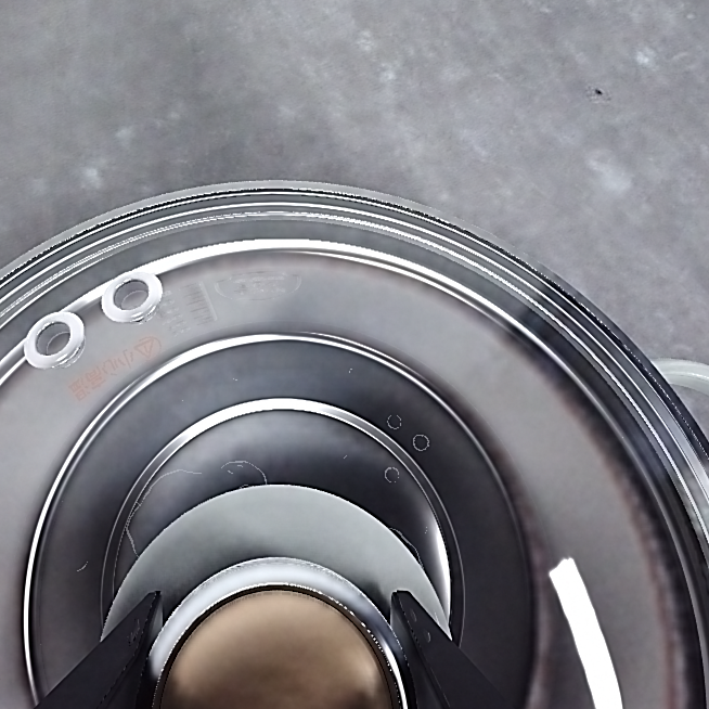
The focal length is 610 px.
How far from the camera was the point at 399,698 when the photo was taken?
10.2 cm

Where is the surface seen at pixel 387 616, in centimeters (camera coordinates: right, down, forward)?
(0.6, 5.0, 12.7)

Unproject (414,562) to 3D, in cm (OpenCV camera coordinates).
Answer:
(1.1, 4.1, 13.2)

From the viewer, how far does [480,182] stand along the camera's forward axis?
1.105 feet

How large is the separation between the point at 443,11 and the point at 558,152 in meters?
0.113

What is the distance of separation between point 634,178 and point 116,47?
0.307 m

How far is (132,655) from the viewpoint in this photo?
0.100 meters

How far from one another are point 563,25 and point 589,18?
0.017 metres

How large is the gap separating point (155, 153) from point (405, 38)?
165 millimetres

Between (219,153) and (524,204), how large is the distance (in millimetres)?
170

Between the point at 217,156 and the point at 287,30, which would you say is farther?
the point at 287,30

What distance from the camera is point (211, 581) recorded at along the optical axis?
4.07 inches

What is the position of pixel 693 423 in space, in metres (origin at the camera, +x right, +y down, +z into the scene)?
(0.085, 0.016, 0.170)

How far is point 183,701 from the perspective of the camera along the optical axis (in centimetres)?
9.7

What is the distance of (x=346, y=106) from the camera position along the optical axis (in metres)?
0.339

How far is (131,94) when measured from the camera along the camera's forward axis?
32.7cm

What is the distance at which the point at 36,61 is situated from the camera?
1.067 feet

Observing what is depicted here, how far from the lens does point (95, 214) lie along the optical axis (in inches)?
12.21
